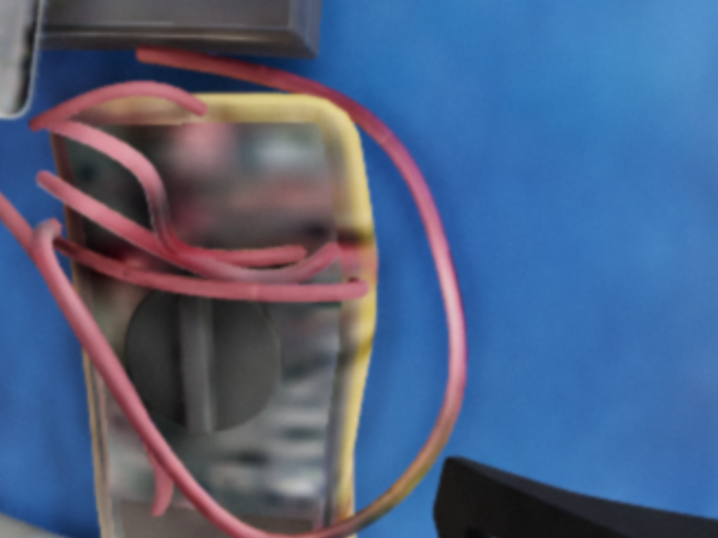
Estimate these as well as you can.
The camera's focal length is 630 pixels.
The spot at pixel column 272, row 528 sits 17 centimeters from the camera.
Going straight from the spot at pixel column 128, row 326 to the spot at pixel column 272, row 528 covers 7 centimeters.
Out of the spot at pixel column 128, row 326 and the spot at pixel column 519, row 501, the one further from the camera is the spot at pixel column 128, row 326.
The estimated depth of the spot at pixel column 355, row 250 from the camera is 15 centimeters.
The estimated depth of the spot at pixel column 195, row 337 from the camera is 15 centimeters.
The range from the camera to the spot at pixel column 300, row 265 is 14 centimeters.
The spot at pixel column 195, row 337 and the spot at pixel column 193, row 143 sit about 5 centimeters from each other.
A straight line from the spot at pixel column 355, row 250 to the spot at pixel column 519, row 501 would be 8 centimeters long.
